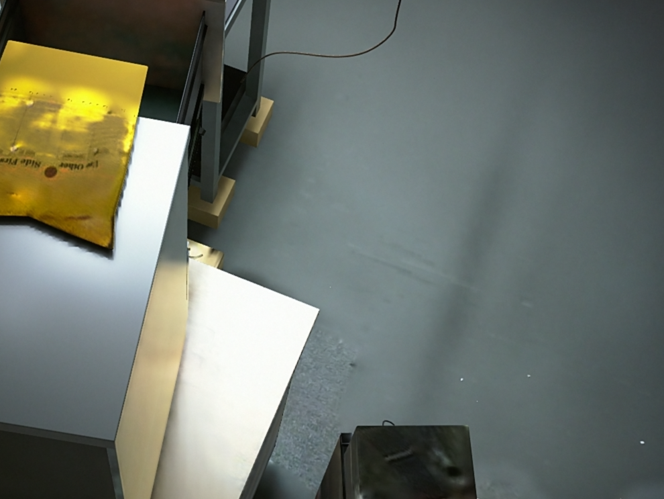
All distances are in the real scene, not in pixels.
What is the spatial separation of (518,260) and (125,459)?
2.092 metres

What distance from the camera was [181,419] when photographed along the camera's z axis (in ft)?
6.572

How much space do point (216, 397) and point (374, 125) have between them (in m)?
1.658

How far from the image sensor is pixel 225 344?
208.9 centimetres

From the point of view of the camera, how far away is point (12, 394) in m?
1.285

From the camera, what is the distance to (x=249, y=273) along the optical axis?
3.170 metres

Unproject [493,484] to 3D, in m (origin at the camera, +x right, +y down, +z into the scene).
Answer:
(0.451, 0.654, 2.948)

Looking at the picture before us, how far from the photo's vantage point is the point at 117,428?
50.46 inches

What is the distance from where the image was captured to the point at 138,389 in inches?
56.28

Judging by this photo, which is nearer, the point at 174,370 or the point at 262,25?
the point at 174,370

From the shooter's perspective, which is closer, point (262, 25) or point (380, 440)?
point (380, 440)

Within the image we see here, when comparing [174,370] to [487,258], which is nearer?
[174,370]

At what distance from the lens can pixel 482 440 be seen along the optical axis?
3.006 metres

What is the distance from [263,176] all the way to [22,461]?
202.1 cm

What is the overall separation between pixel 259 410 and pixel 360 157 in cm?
153.8

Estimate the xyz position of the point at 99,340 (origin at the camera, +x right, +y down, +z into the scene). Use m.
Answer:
(-0.293, 0.115, 1.333)

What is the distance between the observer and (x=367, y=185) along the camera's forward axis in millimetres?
3378
